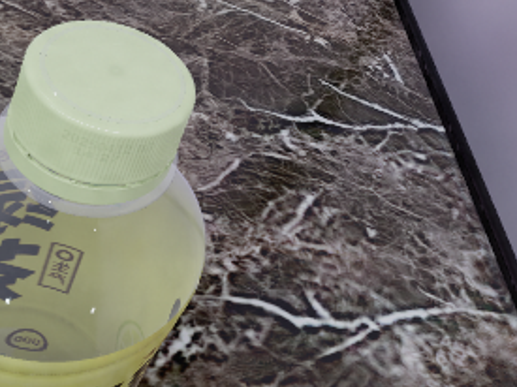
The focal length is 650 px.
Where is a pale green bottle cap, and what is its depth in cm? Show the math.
Location: (46, 123)
Endpoints: (19, 75), (184, 130)
Size in the image = √((184 - 19)² + (130 - 75)²) = 174 px
Physical size ≈ 2.8 cm
Distance from the camera = focal length × physical size / size in the image = 650 × 2.8 / 174 = 10.5 cm
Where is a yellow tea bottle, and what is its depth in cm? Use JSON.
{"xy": [14, 305], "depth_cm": 11.4}
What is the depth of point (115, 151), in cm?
10.6
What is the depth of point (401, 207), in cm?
45.6
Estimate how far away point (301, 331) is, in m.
0.347
